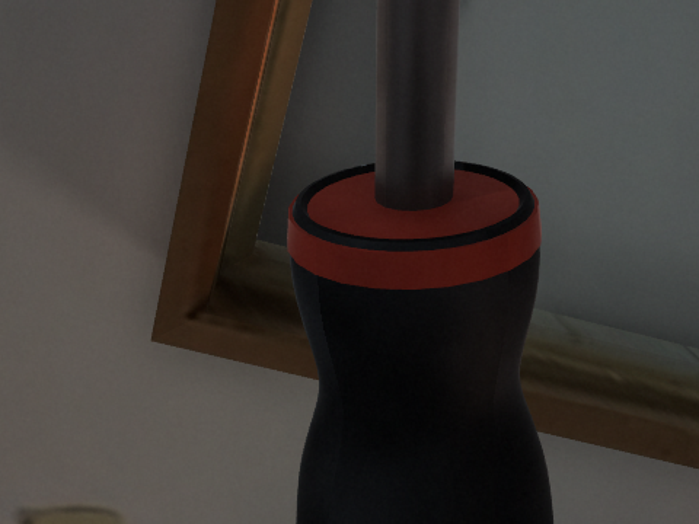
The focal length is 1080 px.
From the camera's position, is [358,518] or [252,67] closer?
[358,518]

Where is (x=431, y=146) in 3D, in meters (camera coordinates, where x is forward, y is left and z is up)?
(0.078, -0.006, 0.008)

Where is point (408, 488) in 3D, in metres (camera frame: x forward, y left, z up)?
(0.083, -0.004, -0.017)

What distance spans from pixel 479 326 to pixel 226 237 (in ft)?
0.297

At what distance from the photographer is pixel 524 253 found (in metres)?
0.078

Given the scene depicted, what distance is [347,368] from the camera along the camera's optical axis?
81mm

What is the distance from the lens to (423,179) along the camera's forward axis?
7.9cm

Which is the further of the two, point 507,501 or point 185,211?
point 185,211

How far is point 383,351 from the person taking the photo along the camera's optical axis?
7.8cm

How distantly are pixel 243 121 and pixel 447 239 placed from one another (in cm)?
7.6

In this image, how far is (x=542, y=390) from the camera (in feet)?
0.540

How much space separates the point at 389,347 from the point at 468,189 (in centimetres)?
1.5

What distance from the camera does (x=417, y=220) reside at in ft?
0.258

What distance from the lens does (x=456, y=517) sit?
0.083 metres

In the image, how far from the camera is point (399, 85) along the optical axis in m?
0.077

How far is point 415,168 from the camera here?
79mm

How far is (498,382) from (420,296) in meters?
0.012

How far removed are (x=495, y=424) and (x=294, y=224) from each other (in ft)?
0.072

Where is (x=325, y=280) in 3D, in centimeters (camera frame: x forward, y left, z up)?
(7.8, 0.2, -0.1)

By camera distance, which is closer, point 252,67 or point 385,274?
point 385,274
